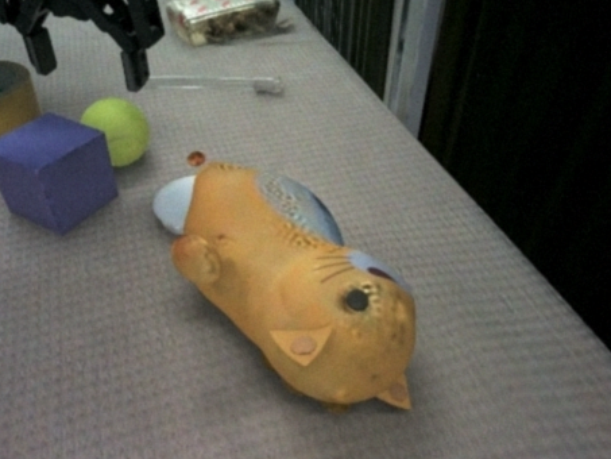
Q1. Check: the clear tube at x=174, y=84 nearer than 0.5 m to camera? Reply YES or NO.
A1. NO

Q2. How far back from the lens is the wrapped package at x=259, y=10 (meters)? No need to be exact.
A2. roughly 0.80 m

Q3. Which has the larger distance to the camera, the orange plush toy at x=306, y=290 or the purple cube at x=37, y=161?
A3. the purple cube

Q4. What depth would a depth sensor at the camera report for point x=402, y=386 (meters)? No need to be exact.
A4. roughly 0.36 m

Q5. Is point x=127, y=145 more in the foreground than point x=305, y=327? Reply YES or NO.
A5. NO

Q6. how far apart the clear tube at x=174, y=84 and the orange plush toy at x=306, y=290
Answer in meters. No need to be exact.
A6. roughly 0.44 m

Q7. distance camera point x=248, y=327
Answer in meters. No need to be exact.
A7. roughly 0.37 m

